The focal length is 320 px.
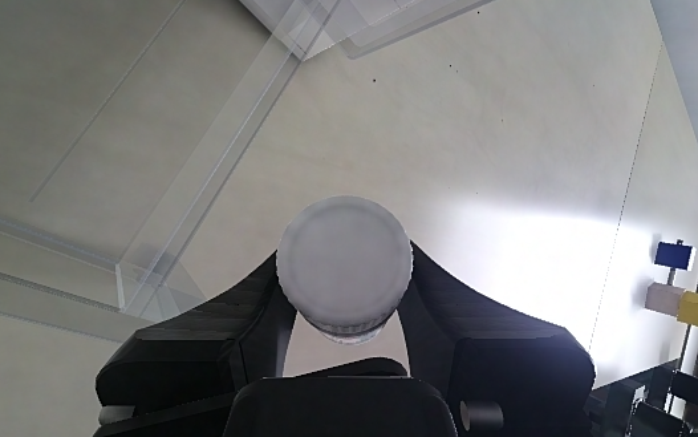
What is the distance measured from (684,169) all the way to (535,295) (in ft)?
2.811

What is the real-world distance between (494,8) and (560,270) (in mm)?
371

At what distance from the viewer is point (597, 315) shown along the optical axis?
2.017 feet

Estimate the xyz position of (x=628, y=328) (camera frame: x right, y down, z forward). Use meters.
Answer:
(0.668, 0.264, 0.775)

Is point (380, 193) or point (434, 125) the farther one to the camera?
point (434, 125)

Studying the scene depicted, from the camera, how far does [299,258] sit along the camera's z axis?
0.269 ft

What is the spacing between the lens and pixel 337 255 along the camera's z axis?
82 millimetres

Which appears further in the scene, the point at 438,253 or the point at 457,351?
the point at 438,253

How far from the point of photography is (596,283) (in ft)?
1.913

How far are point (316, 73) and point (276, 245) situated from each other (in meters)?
0.110

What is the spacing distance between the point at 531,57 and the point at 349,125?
10.12 inches

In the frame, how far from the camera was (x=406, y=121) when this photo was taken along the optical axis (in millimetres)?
248

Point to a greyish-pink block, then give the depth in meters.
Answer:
(657, 295), 0.824 meters

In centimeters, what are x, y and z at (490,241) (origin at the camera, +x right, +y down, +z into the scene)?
(15.2, 2.4, 34.6)

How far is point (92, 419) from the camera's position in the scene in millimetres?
152

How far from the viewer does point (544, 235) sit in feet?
1.397

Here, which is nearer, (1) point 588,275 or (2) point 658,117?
(1) point 588,275

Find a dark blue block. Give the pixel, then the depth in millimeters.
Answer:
(674, 258), 813 millimeters

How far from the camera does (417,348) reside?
0.282 ft
